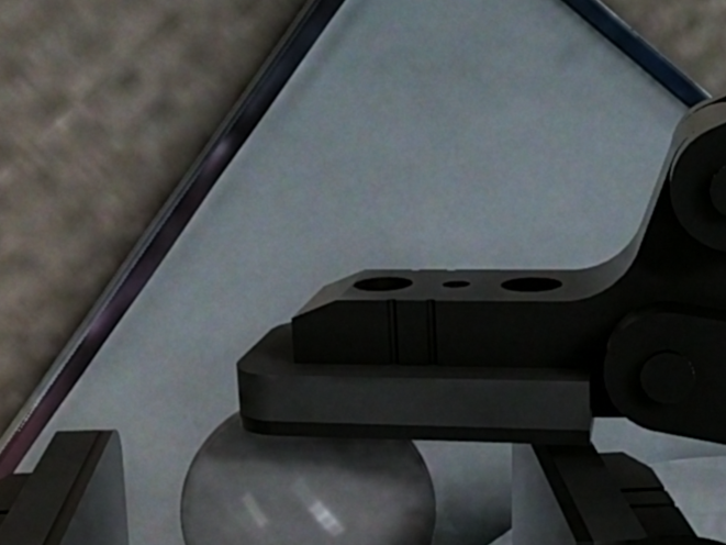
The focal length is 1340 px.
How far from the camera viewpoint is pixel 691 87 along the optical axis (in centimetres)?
24.4

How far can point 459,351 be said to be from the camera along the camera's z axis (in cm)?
13.8

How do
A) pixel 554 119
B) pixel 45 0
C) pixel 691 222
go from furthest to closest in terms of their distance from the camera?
pixel 554 119 > pixel 45 0 > pixel 691 222

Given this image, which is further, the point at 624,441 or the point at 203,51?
the point at 624,441

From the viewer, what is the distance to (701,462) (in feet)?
0.802

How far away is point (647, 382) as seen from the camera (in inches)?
5.02

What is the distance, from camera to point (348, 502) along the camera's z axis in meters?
0.151

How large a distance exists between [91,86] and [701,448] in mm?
136

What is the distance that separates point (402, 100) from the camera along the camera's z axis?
229 mm

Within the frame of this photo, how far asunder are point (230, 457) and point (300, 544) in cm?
1.3

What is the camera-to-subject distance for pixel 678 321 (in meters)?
0.127

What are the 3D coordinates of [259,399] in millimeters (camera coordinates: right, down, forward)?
(-11, 13, 140)

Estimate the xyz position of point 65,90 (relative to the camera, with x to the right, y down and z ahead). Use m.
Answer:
(-0.048, -0.029, 0.216)

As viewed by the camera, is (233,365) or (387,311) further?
(233,365)

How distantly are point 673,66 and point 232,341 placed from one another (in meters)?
0.093

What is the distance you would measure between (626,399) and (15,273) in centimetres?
12.3

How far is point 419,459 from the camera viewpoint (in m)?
0.153

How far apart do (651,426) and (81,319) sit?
0.121m

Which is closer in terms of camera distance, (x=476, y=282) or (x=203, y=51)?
(x=476, y=282)

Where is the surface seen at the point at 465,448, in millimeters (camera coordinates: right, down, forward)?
(19, 32, 248)

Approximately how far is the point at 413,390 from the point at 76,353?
9.9 cm

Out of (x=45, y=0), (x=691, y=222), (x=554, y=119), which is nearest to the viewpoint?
(x=691, y=222)

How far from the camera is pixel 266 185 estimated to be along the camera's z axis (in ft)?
0.738
